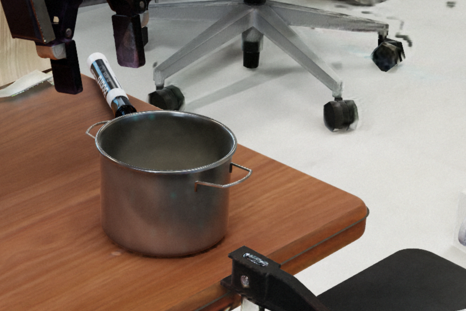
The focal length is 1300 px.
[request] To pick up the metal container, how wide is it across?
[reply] 0.104 meters
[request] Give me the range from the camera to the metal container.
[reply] 0.870 meters
